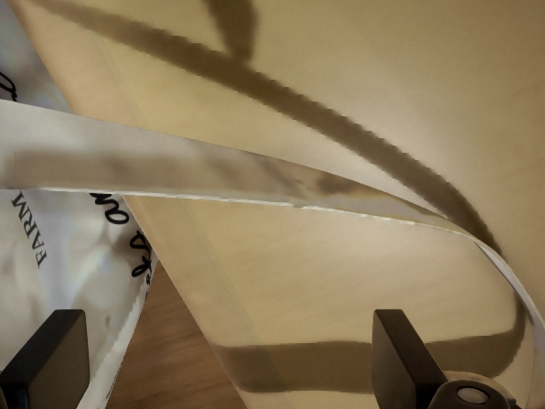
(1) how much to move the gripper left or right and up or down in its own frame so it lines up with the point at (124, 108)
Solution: 45 mm left, 56 mm up.
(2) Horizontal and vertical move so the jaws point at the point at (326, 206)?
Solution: 30 mm right, 27 mm up.
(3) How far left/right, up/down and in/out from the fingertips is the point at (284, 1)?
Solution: 18 mm right, 95 mm up, 70 mm forward.
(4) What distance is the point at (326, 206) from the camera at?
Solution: 175 mm.
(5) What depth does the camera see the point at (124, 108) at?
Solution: 213 mm.
